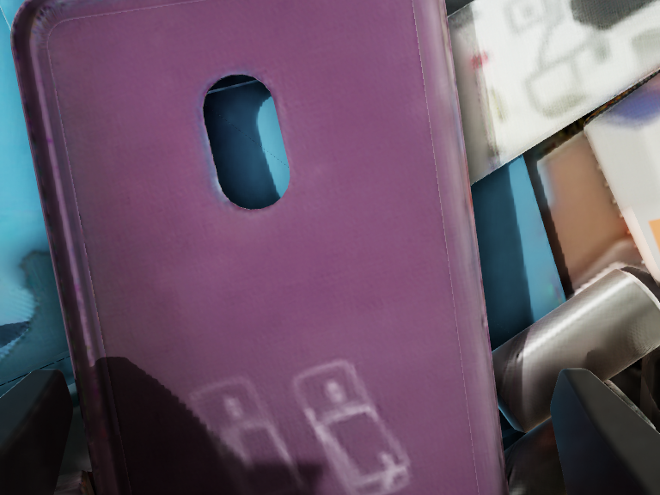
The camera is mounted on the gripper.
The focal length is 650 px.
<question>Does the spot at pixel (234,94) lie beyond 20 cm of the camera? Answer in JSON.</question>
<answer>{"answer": false}</answer>
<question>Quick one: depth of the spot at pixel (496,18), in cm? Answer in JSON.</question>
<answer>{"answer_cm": 12.0}</answer>
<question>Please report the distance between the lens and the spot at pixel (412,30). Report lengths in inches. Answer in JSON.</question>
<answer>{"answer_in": 4.4}</answer>
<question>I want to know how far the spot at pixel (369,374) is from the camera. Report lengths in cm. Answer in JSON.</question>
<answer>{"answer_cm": 11.6}</answer>
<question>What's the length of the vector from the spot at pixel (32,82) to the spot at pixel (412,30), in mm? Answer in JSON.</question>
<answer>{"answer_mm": 65}</answer>
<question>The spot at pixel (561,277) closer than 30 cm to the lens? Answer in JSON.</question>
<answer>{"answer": true}</answer>
